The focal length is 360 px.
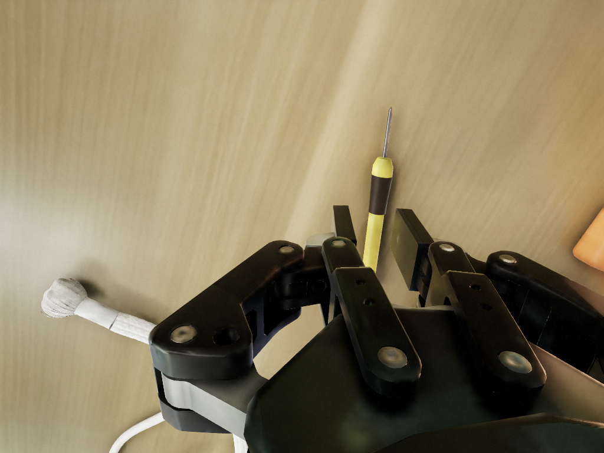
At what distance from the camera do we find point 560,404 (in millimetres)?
73

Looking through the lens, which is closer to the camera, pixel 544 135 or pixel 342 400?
pixel 342 400

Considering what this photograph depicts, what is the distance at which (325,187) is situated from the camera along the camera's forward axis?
20.1 centimetres

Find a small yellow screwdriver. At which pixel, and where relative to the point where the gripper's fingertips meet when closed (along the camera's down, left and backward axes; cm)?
(376,190), offset (-1.9, -0.7, -1.8)

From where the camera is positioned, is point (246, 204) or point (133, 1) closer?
point (133, 1)

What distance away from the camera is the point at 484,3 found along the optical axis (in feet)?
0.544

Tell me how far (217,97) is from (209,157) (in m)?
0.031

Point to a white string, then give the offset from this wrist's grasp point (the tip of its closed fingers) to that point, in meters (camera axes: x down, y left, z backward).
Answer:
(154,422), offset (0.144, 0.141, -0.093)

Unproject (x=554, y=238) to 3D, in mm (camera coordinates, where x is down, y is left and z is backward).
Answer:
(7, -152, -217)

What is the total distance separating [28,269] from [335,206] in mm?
194

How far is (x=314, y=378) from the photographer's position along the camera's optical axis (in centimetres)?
7.7

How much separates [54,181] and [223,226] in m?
0.094

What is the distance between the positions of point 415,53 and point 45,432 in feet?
1.208

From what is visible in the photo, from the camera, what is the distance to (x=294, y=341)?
0.810ft

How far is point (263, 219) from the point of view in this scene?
8.22 inches

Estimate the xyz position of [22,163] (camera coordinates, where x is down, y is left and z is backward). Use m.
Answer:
(-0.034, 0.150, -0.193)

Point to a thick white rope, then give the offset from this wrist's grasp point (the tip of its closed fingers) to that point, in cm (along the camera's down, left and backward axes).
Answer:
(69, 300), offset (4.3, 16.7, -3.6)

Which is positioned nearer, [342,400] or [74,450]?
[342,400]

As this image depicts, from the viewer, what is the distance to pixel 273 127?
0.187 meters

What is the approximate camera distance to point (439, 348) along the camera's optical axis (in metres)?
0.086
